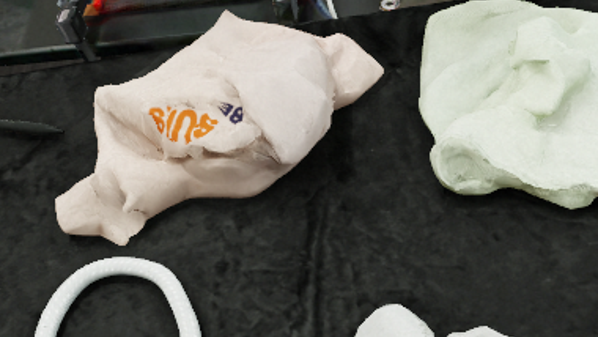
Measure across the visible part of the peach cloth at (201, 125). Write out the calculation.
Real size: about 27.0 cm
Edge pixels: (56, 215), (347, 37)
Size in the image = sqrt((347 - 56)^2 + (215 - 37)^2) = 341 px
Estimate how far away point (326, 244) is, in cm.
51.8
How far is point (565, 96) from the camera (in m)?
0.551
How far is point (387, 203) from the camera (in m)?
0.536
